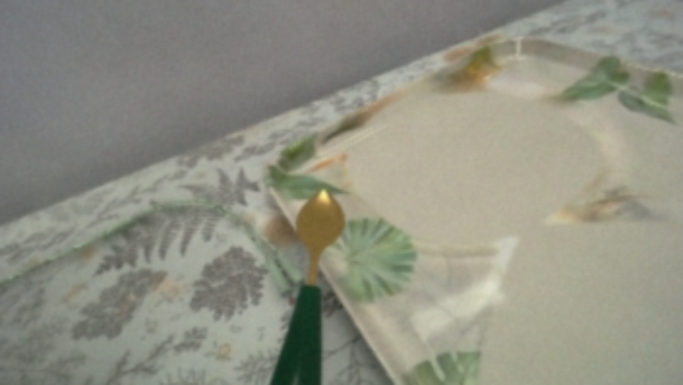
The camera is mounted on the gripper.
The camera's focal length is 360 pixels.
Tell me how far it is between the point at 287,339 and the point at 571,78.
A: 0.342 m B: 0.554 m
A
I need to know if the point at 571,78 is closer than 0.25 m to the camera.
A: No B: Yes
A
Compute the depth of the point at 326,132 in camera coordinates.
A: 0.638 m B: 0.093 m C: 0.336 m D: 0.177 m
C
